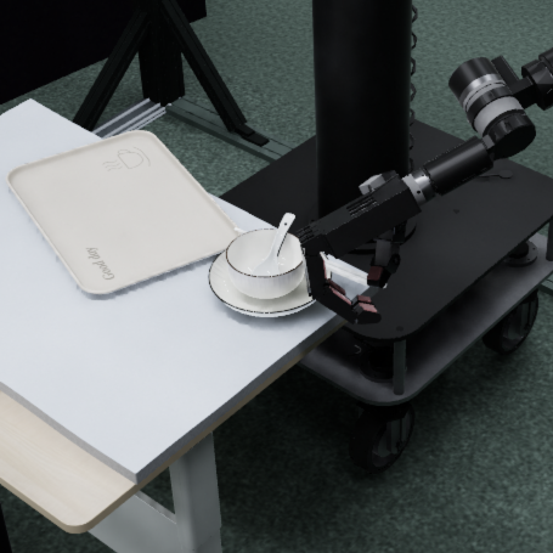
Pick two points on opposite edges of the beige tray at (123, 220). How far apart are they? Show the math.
Actual span ≈ 26.1 cm
Edge pixels: (44, 236), (196, 181)
Apparent span = √((196 − 44)² + (236 − 181)²) = 162 px
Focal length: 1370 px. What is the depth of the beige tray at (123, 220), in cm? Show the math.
Distance = focal length × actual span / apparent span = 1370 × 26.1 / 162 = 220.7 cm
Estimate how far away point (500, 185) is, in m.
2.666
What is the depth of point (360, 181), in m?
2.411
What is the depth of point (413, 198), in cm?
180.3
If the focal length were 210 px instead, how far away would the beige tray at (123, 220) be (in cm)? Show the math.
Distance = focal length × actual span / apparent span = 210 × 26.1 / 162 = 33.8 cm
